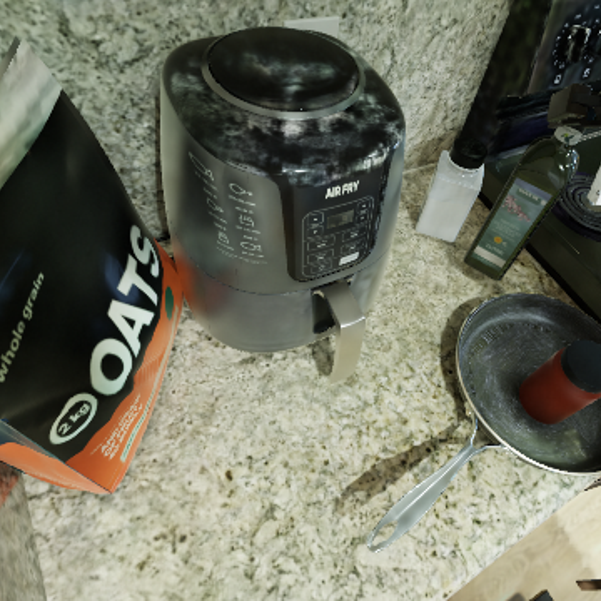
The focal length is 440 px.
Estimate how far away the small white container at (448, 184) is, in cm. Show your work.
Actual size ~ 7.6 cm
Edge pixels: (427, 189), (472, 206)
Size in pixels = sqrt((472 - 427)**2 + (206 - 189)**2) = 48 px
Depth = focal length * actual size / size in pixels = 440 * 7.6 / 48 = 69.7 cm
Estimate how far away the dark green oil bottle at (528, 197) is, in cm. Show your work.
Actual size ~ 7.1 cm
Edge pixels: (506, 183), (549, 211)
Size in pixels = sqrt((549 - 506)**2 + (211 - 183)**2) = 51 px
Depth = focal length * actual size / size in pixels = 440 * 7.1 / 51 = 61.3 cm
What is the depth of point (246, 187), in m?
0.360
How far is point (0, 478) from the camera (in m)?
0.426
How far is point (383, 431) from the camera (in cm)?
56.9
